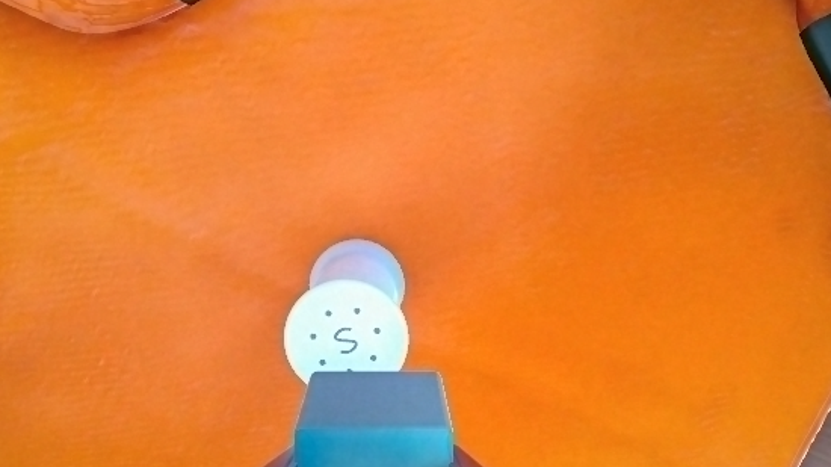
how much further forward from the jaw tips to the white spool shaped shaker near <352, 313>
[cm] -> Around 4.2 centimetres
